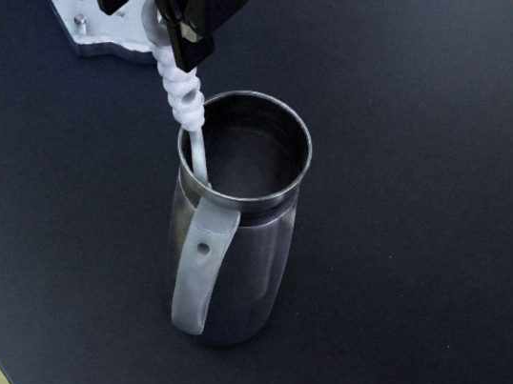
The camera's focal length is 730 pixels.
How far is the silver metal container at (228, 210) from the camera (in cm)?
50.7
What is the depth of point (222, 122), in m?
0.493
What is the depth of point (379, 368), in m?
0.623
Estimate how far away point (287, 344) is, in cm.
63.2
